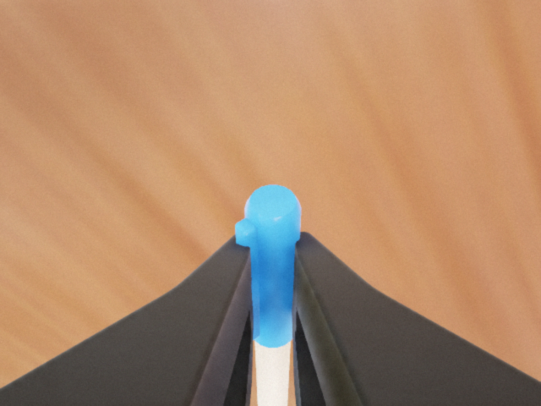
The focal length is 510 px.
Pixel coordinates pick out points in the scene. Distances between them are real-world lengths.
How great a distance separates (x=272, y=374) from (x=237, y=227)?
48mm

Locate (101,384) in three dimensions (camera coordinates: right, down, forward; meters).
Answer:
(-0.012, 0.013, 0.037)

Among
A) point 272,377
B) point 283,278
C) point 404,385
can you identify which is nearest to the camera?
point 404,385

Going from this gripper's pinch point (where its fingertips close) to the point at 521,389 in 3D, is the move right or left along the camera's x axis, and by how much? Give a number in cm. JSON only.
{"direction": "right", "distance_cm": 1.7}

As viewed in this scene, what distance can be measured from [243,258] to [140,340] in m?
0.029

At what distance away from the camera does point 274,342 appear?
10.0 centimetres

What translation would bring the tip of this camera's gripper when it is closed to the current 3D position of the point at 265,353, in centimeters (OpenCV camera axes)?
(-0.2, 2.0, 1.1)

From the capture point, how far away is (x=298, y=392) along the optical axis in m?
0.079

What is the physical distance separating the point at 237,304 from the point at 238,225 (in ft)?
0.063

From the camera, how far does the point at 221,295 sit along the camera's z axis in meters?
0.056

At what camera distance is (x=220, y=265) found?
68 millimetres

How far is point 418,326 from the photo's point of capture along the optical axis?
0.155ft

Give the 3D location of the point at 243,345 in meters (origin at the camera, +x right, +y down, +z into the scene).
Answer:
(-0.004, 0.023, 0.081)

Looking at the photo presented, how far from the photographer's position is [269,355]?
0.106 metres

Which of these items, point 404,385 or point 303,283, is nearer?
point 404,385

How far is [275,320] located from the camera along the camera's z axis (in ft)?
0.312

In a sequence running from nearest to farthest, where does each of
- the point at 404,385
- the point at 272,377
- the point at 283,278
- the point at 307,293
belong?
the point at 404,385 < the point at 307,293 < the point at 283,278 < the point at 272,377

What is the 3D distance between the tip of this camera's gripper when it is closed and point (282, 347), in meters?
0.021

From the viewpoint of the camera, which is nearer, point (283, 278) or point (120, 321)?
point (120, 321)

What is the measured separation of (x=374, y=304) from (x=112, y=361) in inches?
1.06

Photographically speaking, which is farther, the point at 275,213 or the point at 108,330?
the point at 275,213

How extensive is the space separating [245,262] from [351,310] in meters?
0.023

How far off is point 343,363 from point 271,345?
0.205 ft

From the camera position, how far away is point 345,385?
4.1 cm

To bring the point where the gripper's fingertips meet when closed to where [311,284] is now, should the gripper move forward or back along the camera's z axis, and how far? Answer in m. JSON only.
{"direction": "back", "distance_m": 0.035}

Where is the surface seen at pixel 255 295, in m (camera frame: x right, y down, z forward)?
(-0.003, 0.016, 0.090)

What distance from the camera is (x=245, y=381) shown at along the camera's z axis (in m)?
0.078
